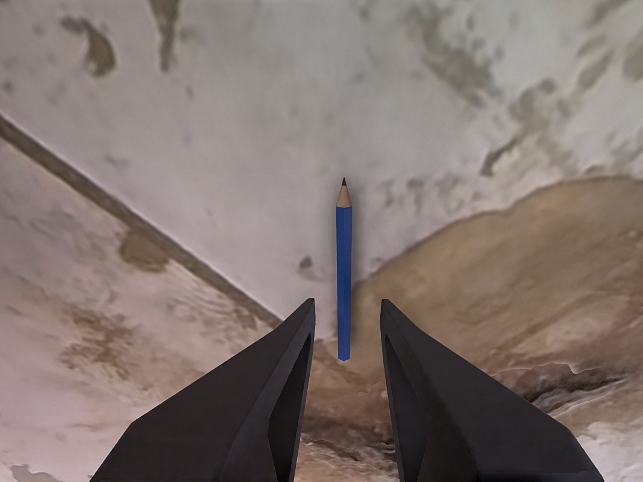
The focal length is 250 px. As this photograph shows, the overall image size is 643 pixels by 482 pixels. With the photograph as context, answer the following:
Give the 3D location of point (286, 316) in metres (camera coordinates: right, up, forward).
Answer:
(-0.016, -0.039, 0.134)

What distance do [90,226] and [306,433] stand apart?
0.536 ft

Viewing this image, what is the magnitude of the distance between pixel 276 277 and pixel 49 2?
0.386ft

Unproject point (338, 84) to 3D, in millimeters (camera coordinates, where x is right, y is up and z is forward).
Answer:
(7, 55, 88)

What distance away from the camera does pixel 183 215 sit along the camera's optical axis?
11.5 cm

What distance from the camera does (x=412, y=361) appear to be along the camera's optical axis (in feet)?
0.21

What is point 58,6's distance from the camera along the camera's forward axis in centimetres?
8.9

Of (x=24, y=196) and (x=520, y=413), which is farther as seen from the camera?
(x=24, y=196)

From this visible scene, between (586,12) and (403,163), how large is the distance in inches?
2.80

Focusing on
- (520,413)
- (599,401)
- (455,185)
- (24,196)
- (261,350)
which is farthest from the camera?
(599,401)

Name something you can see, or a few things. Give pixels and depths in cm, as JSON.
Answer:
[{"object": "blue pencil", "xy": [341, 211], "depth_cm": 10.0}]

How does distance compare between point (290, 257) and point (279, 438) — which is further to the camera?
point (290, 257)

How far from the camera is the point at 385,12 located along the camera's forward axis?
7.8 centimetres

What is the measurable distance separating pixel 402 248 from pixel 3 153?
0.536 ft

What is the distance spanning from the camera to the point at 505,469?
34 millimetres

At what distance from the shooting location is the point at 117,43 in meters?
0.09

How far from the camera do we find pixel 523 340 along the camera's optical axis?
0.13 metres

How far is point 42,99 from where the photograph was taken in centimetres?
10.1
